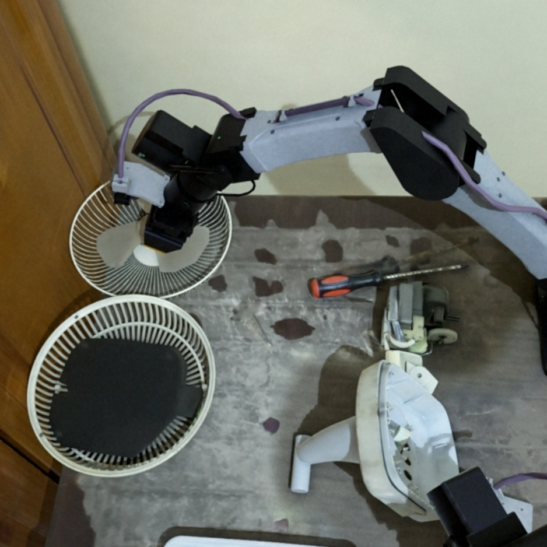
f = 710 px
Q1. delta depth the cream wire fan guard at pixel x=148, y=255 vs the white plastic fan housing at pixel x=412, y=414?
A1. approximately 162 millimeters

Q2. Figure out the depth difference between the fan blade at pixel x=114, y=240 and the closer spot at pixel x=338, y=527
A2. approximately 208 millimeters

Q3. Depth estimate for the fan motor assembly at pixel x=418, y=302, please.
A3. approximately 954 millimeters

